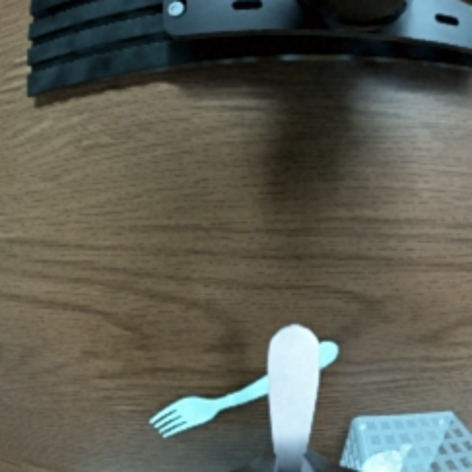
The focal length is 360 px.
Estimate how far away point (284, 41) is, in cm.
18.4
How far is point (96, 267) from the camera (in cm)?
23.4
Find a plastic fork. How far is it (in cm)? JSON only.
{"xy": [288, 358], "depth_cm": 12.3}
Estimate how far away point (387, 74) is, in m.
0.200
